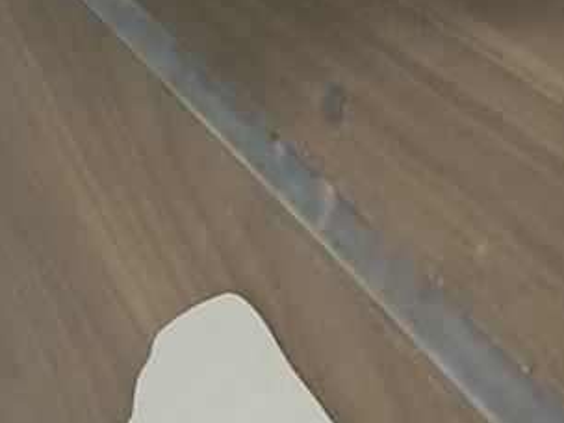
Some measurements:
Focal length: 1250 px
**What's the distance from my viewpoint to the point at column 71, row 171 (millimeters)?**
597 mm

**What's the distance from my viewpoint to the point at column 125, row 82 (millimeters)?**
574 mm

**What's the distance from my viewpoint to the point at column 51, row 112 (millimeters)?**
632 mm

